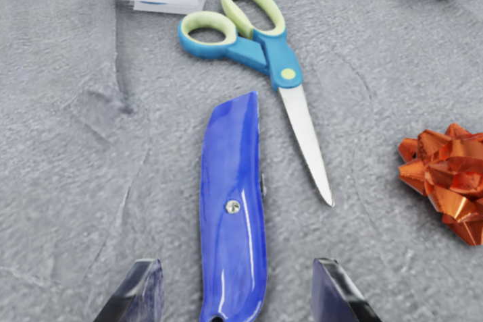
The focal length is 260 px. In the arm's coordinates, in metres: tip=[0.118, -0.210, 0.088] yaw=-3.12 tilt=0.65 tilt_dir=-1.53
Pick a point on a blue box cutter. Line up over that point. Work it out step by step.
Blue box cutter: at (244, 244)
Where the gripper would land: (237, 285)
Offset right in the image: about 0.003 m
Offset up in the image: about 0.019 m
Image right, in the arm's axes = (cos(yaw), sin(yaw)) = (cos(-3.12), sin(-3.12)) = (-1.000, -0.022)
Image up, in the arm's axes = (-sin(yaw), cos(yaw)) = (0.022, -1.000)
Move = offset right * image right + offset up * image up = 0.003 * (-1.000, -0.022) + 0.019 * (0.022, -1.000) = (-0.003, -0.019) m
Goal = tip + move = (0.118, -0.210) + (-0.003, -0.019) = (0.115, -0.229) m
Length of the move = sqrt((-0.003)^2 + (-0.019)^2) = 0.019 m
Already lined up (within 0.02 m)? 0.019 < 0.02, so yes
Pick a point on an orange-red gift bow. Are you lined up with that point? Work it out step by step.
Orange-red gift bow: at (460, 161)
Where the gripper would land: (237, 285)
Offset right in the image: about 0.126 m
Offset up in the image: about 0.066 m
Image right, in the arm's axes = (cos(yaw), sin(yaw)) = (cos(-3.12), sin(-3.12)) = (-1.000, -0.022)
Image up, in the arm's axes = (-sin(yaw), cos(yaw)) = (0.022, -1.000)
Move = offset right * image right + offset up * image up = 0.126 * (-1.000, -0.022) + 0.066 * (0.022, -1.000) = (-0.125, -0.069) m
Goal = tip + move = (0.118, -0.210) + (-0.125, -0.069) = (-0.007, -0.279) m
Length of the move = sqrt((-0.125)^2 + (-0.069)^2) = 0.143 m
Lined up (within 0.02 m)? 0.143 >= 0.02, so no
